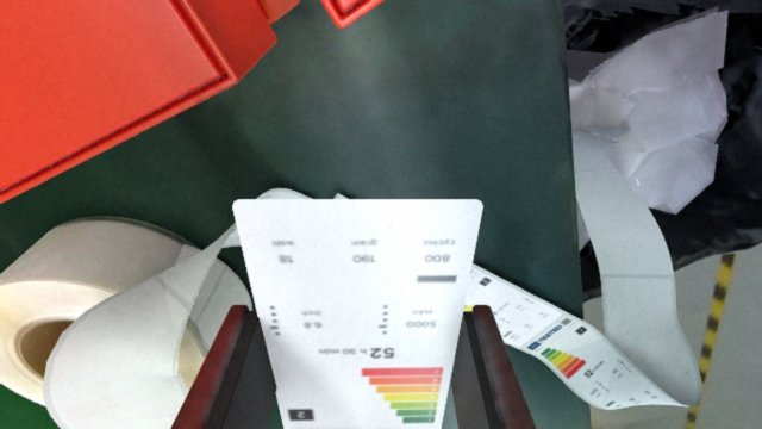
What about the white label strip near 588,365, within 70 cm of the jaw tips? Yep.
